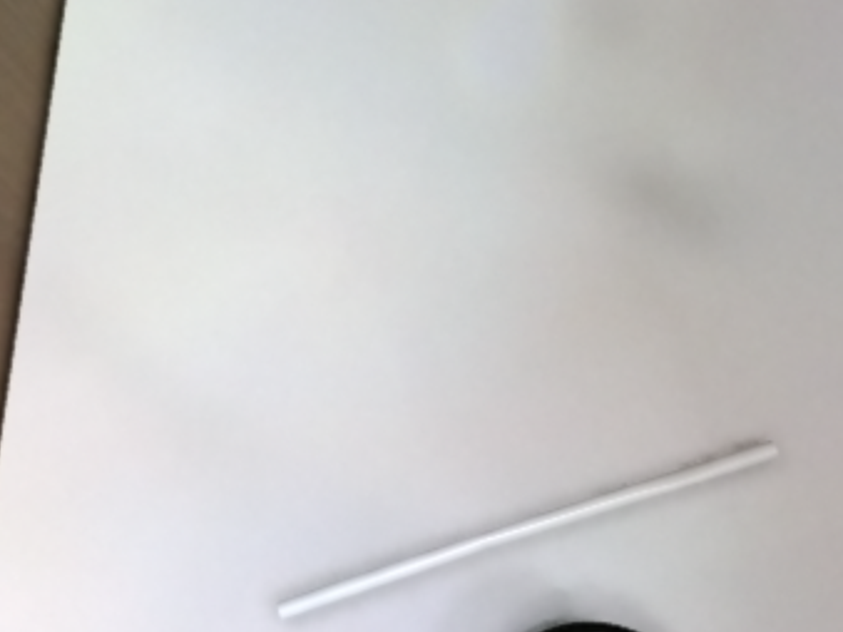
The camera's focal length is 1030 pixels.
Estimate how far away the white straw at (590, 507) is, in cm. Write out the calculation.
Actual size ≈ 21.4 cm
Edge pixels: (278, 610), (775, 447)
Size in the image = sqrt((775 - 278)^2 + (610 - 447)^2) = 523 px
Depth = focal length * actual size / size in the image = 1030 * 21.4 / 523 = 42.1 cm
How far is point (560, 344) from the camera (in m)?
0.449
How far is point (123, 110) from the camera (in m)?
0.491
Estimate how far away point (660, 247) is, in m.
0.458
